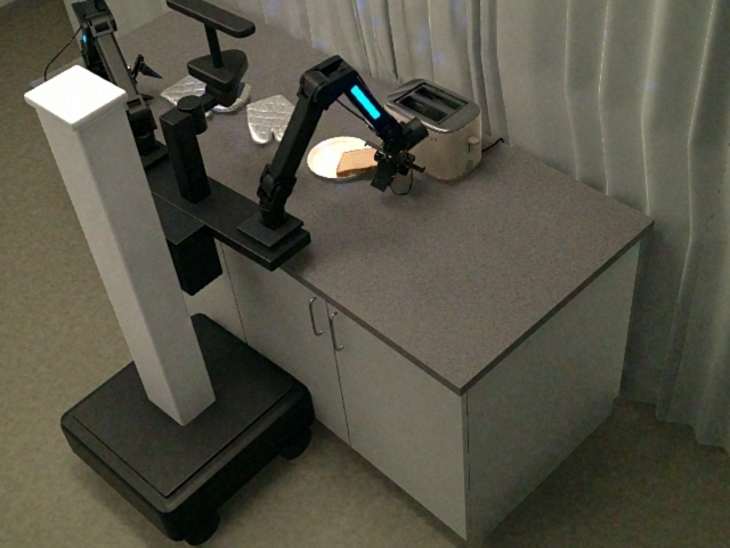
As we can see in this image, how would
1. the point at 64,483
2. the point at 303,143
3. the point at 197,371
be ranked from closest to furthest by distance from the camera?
the point at 303,143
the point at 197,371
the point at 64,483

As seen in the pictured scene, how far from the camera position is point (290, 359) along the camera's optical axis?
115.58 inches

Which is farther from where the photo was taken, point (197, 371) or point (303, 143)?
point (197, 371)

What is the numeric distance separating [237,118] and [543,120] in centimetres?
92.7

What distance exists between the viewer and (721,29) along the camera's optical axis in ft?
6.903

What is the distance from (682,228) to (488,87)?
2.126 ft

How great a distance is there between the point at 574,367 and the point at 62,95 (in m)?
1.465

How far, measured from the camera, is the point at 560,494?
2891 millimetres

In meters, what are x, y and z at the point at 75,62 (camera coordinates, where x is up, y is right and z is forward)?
(0.708, -0.967, 3.317)

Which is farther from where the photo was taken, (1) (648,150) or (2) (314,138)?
(2) (314,138)

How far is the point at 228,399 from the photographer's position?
115.03 inches

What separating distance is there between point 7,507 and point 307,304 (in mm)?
1209

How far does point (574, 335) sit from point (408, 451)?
0.539 metres

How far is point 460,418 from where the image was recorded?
2.328 metres

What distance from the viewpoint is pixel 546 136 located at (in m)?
2.707

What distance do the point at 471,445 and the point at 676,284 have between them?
74.9 cm

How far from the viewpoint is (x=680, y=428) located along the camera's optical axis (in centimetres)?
301.7

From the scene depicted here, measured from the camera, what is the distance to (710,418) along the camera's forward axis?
284.3cm

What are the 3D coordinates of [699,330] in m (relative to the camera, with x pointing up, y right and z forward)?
(-0.154, 0.915, 2.709)

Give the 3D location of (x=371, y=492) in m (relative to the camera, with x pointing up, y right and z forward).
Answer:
(-0.651, 0.019, 2.955)

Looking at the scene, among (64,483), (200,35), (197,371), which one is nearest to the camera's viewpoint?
(197,371)

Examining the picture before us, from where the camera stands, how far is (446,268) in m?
2.461

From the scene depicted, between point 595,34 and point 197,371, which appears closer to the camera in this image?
point 595,34
